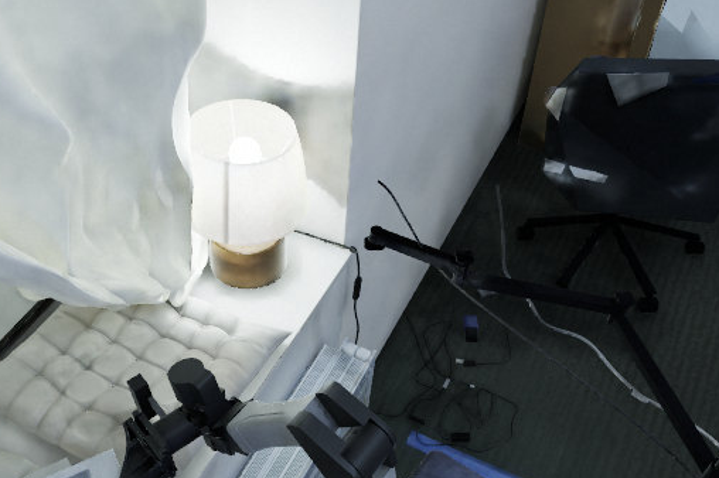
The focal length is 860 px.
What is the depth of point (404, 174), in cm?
213.1
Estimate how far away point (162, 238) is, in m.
1.59
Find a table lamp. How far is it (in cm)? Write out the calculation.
Pixel: (252, 231)
Opposite edges: (248, 99), (251, 288)
Apparent size = √((251 - 248)² + (288 - 99)²) = 189 px
True size ≈ 38.3 cm
Depth = focal length · true size / apparent size = 860 · 38.3 / 189 = 174.3 cm
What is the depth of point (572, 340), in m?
2.71
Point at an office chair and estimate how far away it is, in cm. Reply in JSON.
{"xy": [571, 275], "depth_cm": 277.2}
